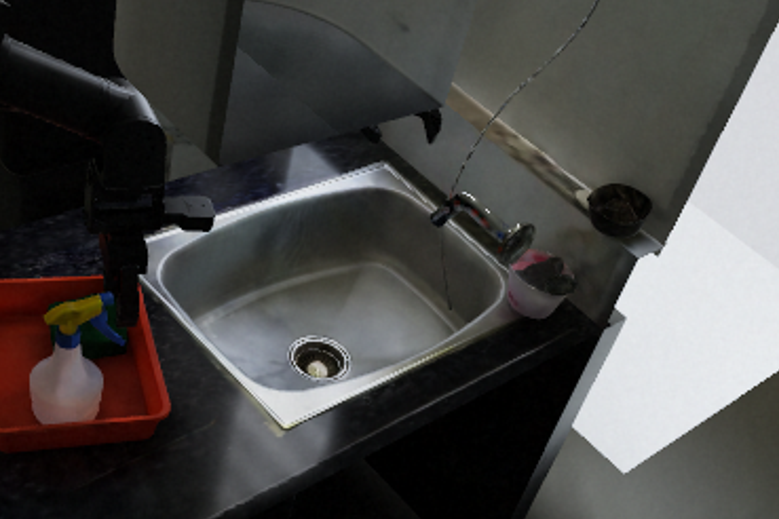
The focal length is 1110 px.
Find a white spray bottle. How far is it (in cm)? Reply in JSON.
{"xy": [62, 385], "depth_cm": 147.8}
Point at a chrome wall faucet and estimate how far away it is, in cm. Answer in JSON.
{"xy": [518, 245], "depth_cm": 158.0}
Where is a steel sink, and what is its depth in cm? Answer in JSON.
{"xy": [355, 290], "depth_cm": 215.8}
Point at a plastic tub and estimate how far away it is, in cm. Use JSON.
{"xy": [537, 304], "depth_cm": 189.1}
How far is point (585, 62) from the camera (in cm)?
186.3
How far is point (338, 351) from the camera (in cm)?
205.9
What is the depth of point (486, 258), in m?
2.02
